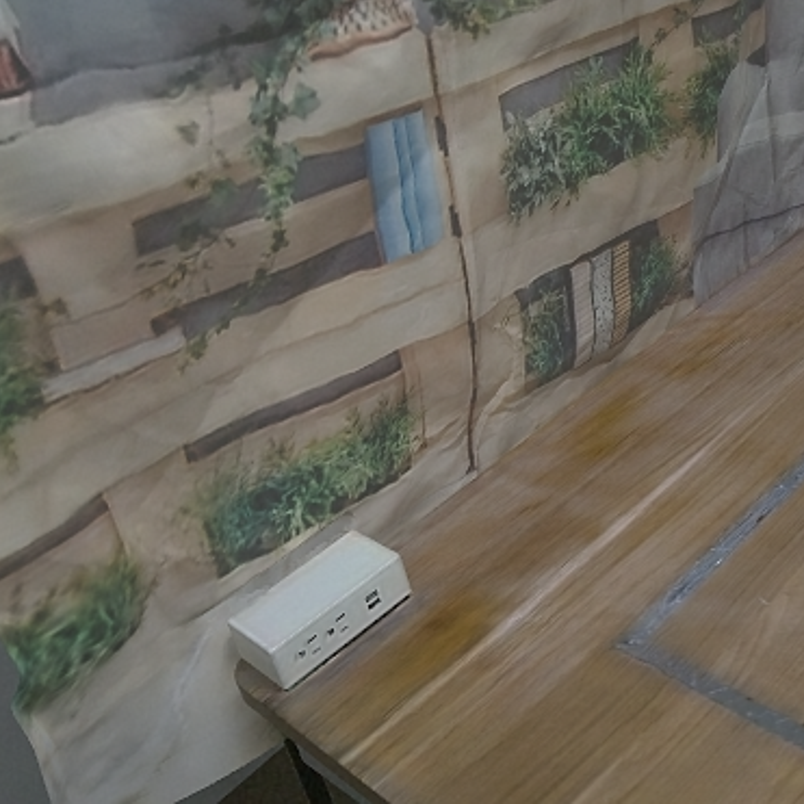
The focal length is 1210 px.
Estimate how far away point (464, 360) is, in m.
1.110
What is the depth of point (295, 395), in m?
1.004
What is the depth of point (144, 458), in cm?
92.1
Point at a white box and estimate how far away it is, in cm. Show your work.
Location: (354, 581)
Opposite edges: (249, 662), (396, 552)
Size in the image = sqrt((396 - 249)**2 + (662 - 552)**2) = 184 px
Real size ~ 15.1 cm
Distance = focal length * real size / size in the image = 1210 * 15.1 / 184 = 99.3 cm
